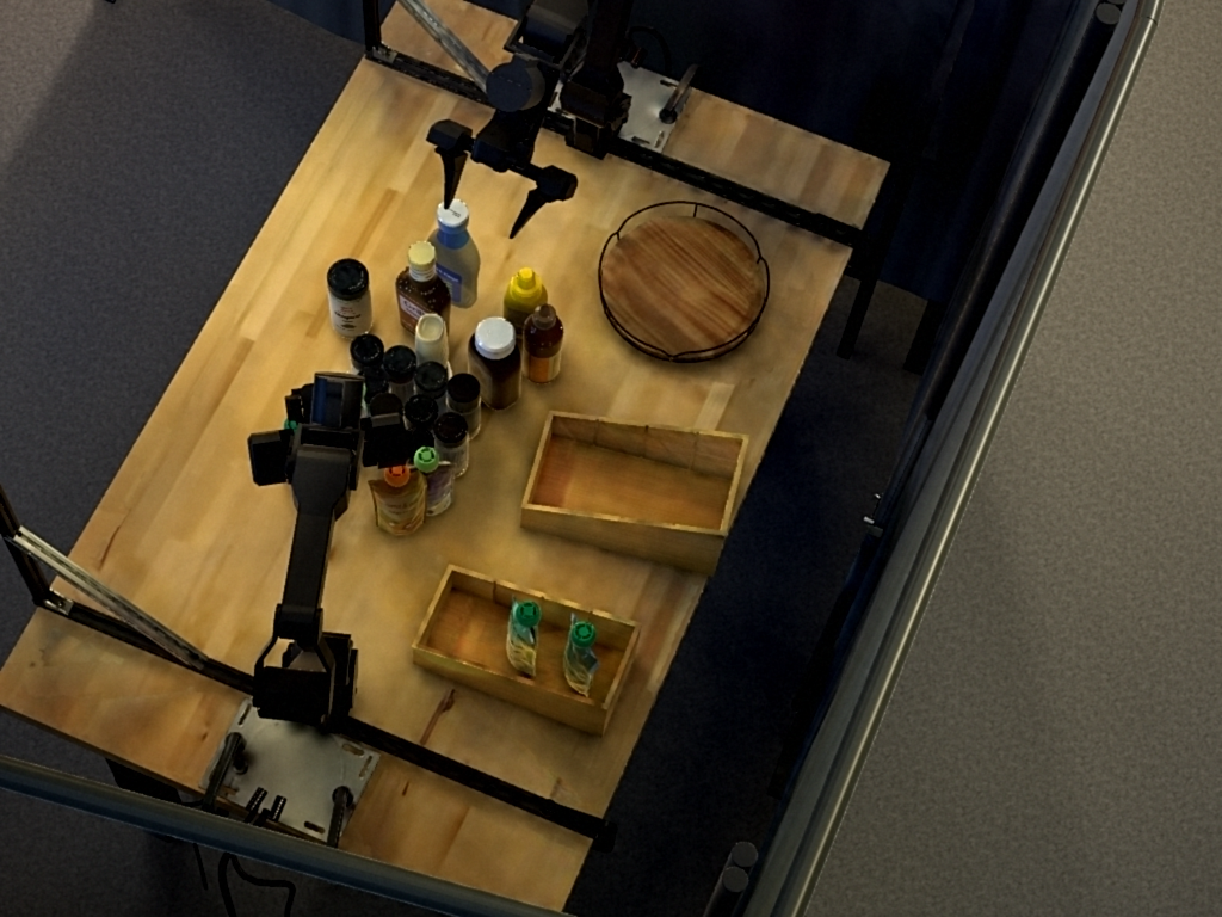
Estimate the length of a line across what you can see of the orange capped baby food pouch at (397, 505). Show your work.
True size ≈ 6.8 cm
Endpoints: (374, 510), (427, 500)
Apparent size = √((427 − 374)² + (510 − 500)²) = 54 px
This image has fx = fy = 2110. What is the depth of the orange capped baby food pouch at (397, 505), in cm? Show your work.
Distance = focal length × true size ÷ apparent size = 2110 × 6.8 ÷ 54 = 265.7 cm
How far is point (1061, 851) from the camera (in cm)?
345.2
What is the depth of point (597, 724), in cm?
261.1
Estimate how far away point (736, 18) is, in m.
3.449
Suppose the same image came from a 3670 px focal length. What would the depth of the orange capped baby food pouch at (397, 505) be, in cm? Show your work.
Distance = focal length × true size ÷ apparent size = 3670 × 6.8 ÷ 54 = 462.1 cm
